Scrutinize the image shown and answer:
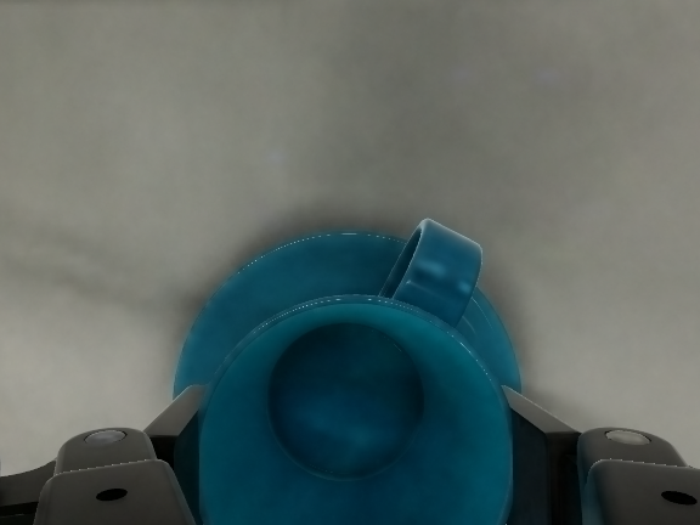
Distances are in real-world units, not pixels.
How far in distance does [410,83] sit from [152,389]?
122 mm

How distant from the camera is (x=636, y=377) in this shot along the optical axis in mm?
166

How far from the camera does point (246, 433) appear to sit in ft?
0.393

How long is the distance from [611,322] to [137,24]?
17.0 cm

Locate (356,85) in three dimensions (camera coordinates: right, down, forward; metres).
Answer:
(0.002, -0.054, 0.162)

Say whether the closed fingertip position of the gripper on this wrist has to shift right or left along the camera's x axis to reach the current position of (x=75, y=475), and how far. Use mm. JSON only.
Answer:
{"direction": "left", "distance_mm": 23}

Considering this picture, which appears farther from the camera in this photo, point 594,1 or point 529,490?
point 594,1

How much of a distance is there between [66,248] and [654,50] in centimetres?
18.8

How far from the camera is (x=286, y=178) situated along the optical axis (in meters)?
0.161

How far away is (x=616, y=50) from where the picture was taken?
0.165 m

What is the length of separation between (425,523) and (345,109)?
11.3cm

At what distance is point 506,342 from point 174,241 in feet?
0.333

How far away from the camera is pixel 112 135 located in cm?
15.9

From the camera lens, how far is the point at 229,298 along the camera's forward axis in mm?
149

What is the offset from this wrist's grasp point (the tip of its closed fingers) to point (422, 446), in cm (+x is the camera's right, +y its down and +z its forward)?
(1.8, 0.8, 1.1)

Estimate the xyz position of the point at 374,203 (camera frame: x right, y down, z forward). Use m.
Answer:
(0.007, -0.018, 0.162)

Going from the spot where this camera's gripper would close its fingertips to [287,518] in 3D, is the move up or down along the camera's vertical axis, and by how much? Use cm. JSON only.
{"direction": "down", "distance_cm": 1.9}

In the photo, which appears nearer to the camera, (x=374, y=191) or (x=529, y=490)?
(x=529, y=490)

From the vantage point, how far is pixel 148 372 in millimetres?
160

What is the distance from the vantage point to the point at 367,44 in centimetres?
16.2

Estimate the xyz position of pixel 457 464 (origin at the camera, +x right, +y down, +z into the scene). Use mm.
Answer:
(23, 43, 116)

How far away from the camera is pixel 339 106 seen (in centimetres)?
16.1

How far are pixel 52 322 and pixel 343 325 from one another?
0.303 feet

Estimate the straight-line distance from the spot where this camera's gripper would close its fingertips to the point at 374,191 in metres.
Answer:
0.072
